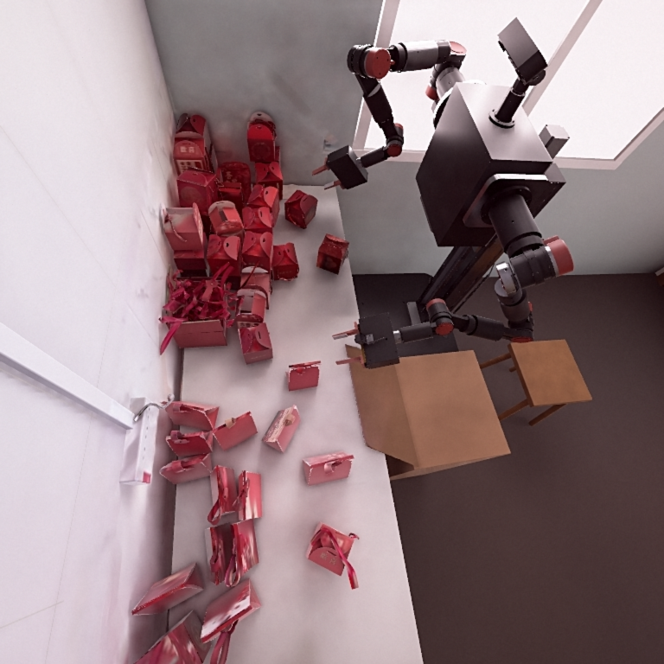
The reddish-pink open box at (200, 334) and the brown cardboard at (374, 384) are 56.7 centimeters apart.
A string stretched from the large cardboard box at (442, 423) to the red patterned gift box at (337, 254) would measure 66.9 centimeters.
distance from the spot at pixel (241, 660) to the red white bag at (215, 616) is roughly 15.8 centimeters
The distance between the lens and the red white bag at (215, 616) is 75.8 centimeters.
Seen from the camera, the large cardboard box at (442, 423) lies at a depth of 113.4 centimeters.
The distance between the camera and the brown cardboard at (374, 384) comes out to 115.6 centimeters.
The distance from the camera to the spot at pixel (578, 169) minus the distance to the spot at pixel (54, 609) comes out to 118.4 centimeters.
